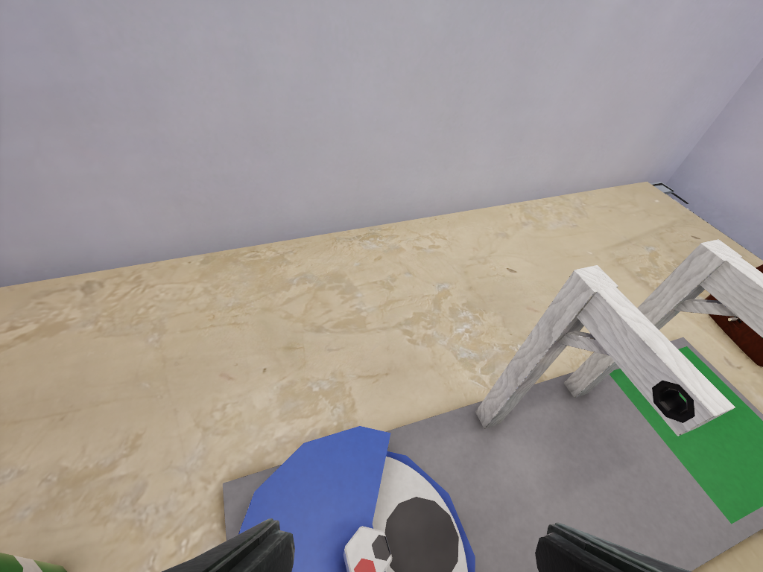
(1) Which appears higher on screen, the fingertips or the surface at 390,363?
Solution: In the shot, the surface at 390,363 appears higher than the fingertips.
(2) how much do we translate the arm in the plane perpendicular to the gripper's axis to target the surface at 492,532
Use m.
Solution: Approximately 0.081 m right and 0.198 m down.
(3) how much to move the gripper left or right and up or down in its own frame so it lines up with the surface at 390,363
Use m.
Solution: The gripper should go 0.001 m right and 0.125 m down.
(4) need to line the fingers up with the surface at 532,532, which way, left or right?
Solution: Looks like right.
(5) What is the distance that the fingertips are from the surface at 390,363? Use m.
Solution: Close to 0.311 m.
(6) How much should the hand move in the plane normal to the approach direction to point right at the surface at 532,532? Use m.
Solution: The sideways and vertical offset from the gripper's axis to the surface at 532,532 is 0.114 m right and 0.201 m down.
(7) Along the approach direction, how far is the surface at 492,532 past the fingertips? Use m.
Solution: 0.147 m.
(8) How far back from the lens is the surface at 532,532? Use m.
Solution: 0.300 m.
